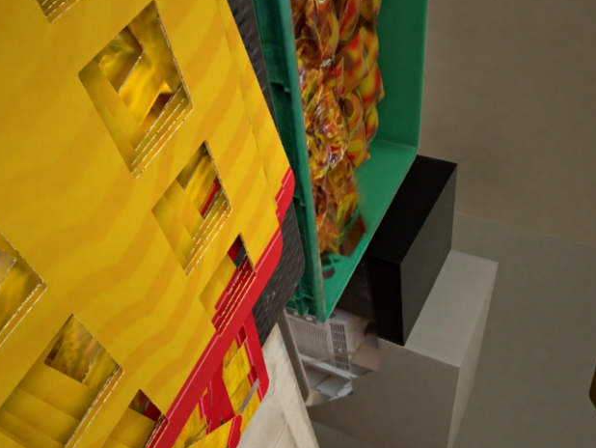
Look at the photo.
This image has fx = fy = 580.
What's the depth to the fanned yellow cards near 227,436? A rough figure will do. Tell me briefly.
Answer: Close to 49 cm.
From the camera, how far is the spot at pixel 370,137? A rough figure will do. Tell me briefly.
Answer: Approximately 91 cm.
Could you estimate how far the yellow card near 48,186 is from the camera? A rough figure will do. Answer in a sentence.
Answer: I'd estimate 15 cm.
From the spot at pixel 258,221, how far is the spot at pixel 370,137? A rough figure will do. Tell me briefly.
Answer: About 67 cm.
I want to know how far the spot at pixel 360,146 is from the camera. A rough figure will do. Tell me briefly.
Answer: Estimated at 88 cm.
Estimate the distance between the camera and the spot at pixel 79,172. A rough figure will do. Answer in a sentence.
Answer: I'd estimate 16 cm.
